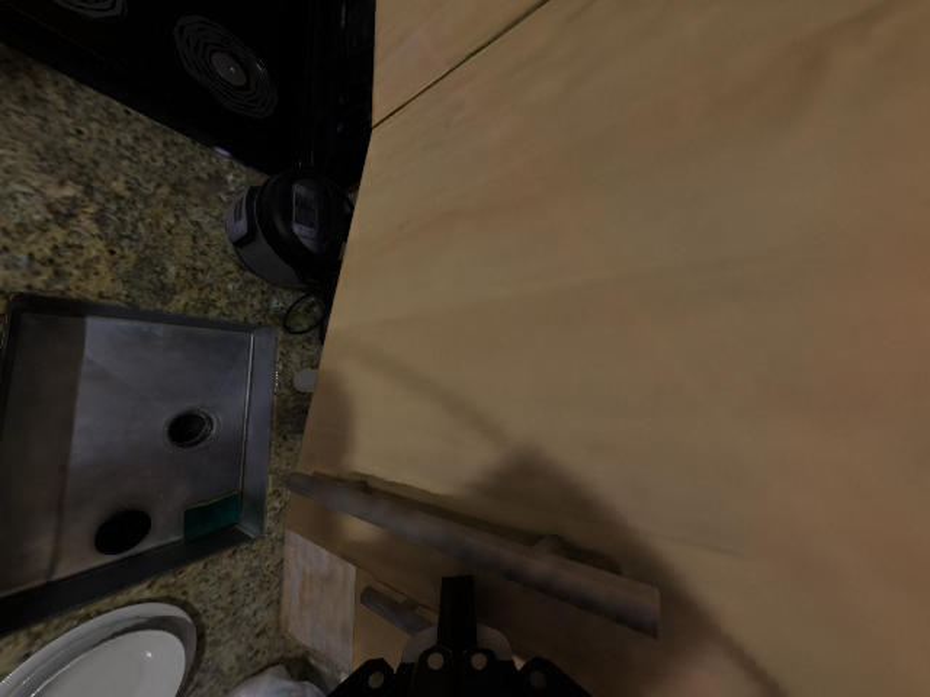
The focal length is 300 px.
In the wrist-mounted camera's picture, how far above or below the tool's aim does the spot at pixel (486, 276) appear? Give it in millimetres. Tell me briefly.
Approximately 163 millimeters up.

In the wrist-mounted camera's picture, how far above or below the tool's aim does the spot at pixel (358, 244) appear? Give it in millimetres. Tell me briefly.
Approximately 225 millimeters up.

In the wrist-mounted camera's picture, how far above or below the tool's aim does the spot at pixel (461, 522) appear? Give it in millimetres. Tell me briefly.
Approximately 27 millimeters up.

